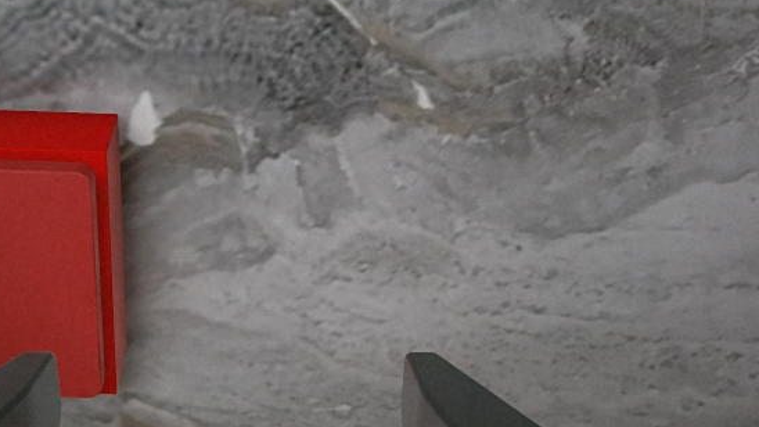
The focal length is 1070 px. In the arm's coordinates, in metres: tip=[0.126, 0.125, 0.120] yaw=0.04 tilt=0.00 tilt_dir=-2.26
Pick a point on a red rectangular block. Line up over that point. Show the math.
Red rectangular block: at (20, 294)
Spot straight below the gripper: (247, 73)
Error right in the picture ≈ -0.050 m
Error up in the picture ≈ -0.042 m
Picture right, in the arm's axes = (cos(yaw), sin(yaw)) = (cos(0.04), sin(0.04)) = (0.999, 0.040)
Picture up, in the arm's axes = (-sin(yaw), cos(yaw)) = (-0.040, 0.999)
Move = error right × picture right + error up × picture up = -0.050 × (0.999, 0.040) + (-0.042) × (-0.040, 0.999) = (-0.048, -0.044) m
Target = tip + move = (0.126, 0.125) + (-0.048, -0.044) = (0.078, 0.081) m
Length of the move = √((-0.048)² + (-0.044)²) = 0.065 m
Lined up before moving (within 0.02 m)? 0.065 ≥ 0.02, so no
